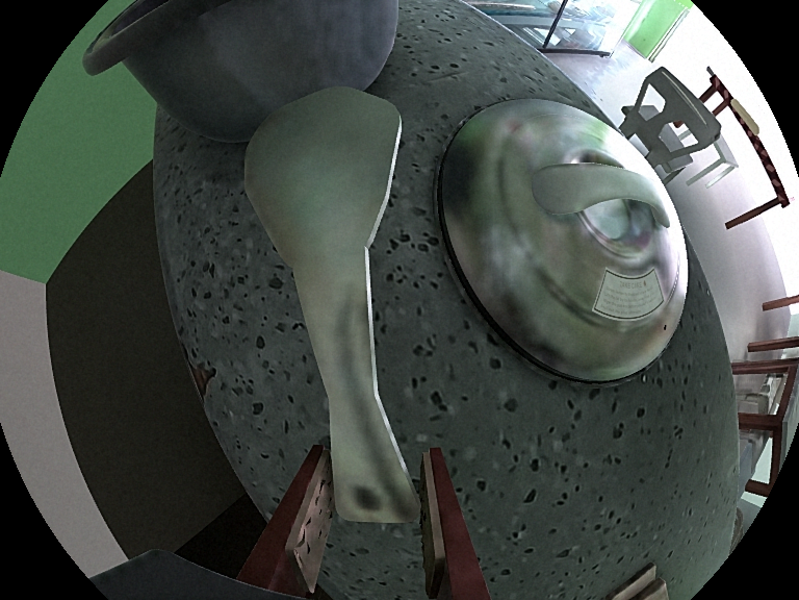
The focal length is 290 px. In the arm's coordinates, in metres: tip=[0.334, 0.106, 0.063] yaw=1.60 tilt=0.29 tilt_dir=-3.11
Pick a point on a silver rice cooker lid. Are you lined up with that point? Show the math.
Silver rice cooker lid: pixel (547, 224)
Spot straight below the gripper: (389, 410)
Offset right in the picture: about 0.107 m
Offset up in the picture: about 0.120 m
Picture right, in the arm's axes = (cos(yaw), sin(yaw)) = (cos(1.60), sin(1.60)) = (-0.029, 1.000)
Picture up, in the arm's axes = (-sin(yaw), cos(yaw)) = (-1.000, -0.029)
Move = offset right * picture right + offset up * picture up = 0.107 * (-0.029, 1.000) + 0.120 * (-1.000, -0.029) = (-0.123, 0.104) m
Target = tip + move = (0.334, 0.106) + (-0.123, 0.104) = (0.211, 0.210) m
Length of the move = sqrt((-0.123)^2 + 0.104^2) = 0.161 m
Lined up (within 0.02 m)? 0.161 >= 0.02, so no
